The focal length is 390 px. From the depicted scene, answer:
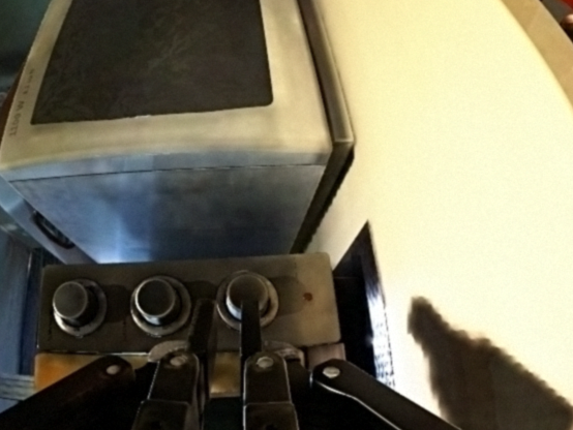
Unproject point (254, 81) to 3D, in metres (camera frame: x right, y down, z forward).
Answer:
(-0.024, -0.110, 0.305)

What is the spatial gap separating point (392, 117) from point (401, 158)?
0.029 metres

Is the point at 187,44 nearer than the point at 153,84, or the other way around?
the point at 153,84

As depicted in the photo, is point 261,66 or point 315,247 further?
point 315,247

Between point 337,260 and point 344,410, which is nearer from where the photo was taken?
point 344,410

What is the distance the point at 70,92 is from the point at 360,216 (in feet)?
0.866

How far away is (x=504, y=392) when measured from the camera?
131 mm

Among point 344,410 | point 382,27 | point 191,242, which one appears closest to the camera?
point 344,410

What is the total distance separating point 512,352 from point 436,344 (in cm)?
6.3

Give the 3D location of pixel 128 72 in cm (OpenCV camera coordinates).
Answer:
(-13.0, -12.0, 29.1)

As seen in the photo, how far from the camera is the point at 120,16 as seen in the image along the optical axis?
0.322 metres

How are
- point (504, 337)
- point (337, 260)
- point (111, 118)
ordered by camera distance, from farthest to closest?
point (337, 260)
point (111, 118)
point (504, 337)

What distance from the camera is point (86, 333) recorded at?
23.6 cm

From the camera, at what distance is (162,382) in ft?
0.299

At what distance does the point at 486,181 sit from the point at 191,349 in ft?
0.428

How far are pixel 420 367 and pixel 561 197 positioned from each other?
13.8 centimetres

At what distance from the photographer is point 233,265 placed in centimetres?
27.5

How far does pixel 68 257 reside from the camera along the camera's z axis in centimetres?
53.0

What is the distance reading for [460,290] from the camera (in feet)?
0.556

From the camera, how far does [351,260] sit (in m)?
0.334

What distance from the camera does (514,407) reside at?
123mm

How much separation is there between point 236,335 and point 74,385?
17.2 cm

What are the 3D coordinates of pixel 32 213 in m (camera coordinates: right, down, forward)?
(-0.305, -0.003, 0.399)
